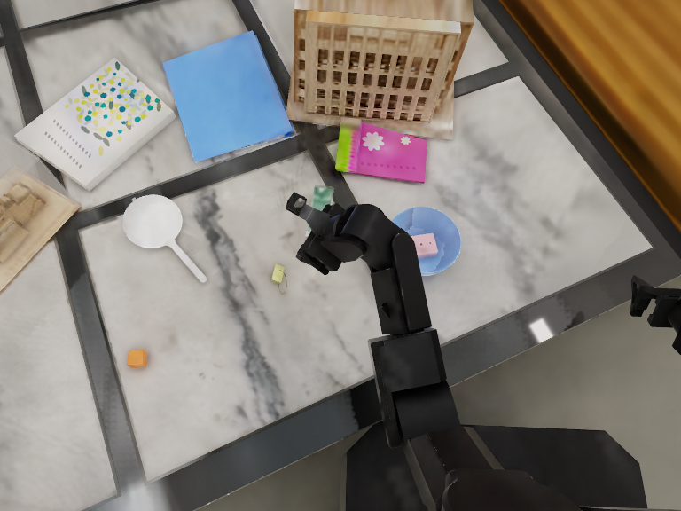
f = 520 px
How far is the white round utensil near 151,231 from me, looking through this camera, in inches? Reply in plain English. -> Close to 42.7 inches.
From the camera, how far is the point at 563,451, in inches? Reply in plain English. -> The camera is 42.3 inches from the point at 563,451.
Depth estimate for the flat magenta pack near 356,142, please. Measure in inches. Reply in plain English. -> Close to 46.8 inches.
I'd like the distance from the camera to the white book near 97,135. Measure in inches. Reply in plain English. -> It's roughly 45.4 inches from the lens.
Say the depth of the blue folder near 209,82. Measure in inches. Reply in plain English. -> Looks like 48.7 inches.
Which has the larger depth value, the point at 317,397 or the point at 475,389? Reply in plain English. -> the point at 475,389
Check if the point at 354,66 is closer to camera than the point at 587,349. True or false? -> True.
